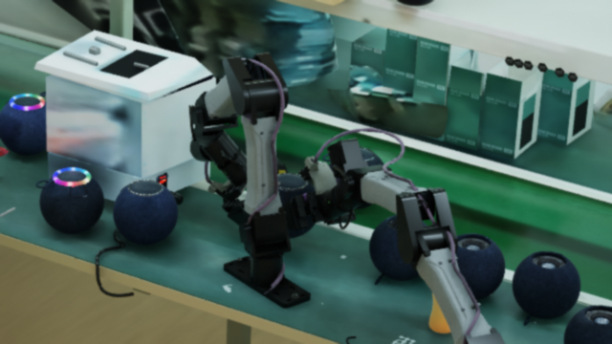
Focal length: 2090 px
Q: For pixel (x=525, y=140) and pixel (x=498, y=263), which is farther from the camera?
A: Pixel (x=525, y=140) is more distant.
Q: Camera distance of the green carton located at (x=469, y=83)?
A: Its depth is about 15.2 feet.
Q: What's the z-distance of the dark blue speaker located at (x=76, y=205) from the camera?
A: 13.7 feet from the camera.
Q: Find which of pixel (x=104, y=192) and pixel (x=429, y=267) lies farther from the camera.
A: pixel (x=104, y=192)
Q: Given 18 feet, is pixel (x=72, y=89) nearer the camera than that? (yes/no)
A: Yes
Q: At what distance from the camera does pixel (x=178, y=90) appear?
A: 14.0 feet from the camera.
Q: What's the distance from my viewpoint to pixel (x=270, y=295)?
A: 13.2 feet.
